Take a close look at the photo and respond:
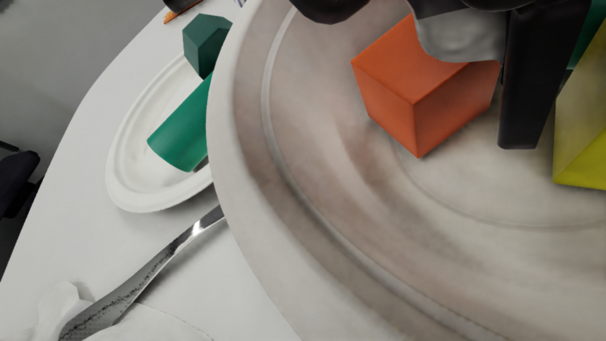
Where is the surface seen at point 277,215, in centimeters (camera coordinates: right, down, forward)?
(-0.4, 0.7, 3.8)

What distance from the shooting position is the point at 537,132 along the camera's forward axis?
1.85 inches

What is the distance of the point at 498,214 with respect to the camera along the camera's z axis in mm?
71

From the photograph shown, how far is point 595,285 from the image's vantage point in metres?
0.054

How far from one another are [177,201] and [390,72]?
0.110m

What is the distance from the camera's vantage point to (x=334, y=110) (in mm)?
96

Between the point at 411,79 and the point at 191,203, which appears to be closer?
the point at 411,79

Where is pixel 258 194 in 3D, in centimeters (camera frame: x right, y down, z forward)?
(-0.7, 0.4, 4.0)

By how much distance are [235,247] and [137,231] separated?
7.9 centimetres

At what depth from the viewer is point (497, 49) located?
38mm

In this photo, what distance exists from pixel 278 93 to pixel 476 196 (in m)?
0.068

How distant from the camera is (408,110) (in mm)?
66

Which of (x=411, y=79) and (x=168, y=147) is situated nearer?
(x=411, y=79)

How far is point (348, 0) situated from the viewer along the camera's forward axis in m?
0.032

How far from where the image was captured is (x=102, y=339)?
10.7 cm

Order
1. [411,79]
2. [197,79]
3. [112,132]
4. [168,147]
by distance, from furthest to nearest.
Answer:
[112,132] > [197,79] > [168,147] > [411,79]

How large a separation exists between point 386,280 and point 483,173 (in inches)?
2.42
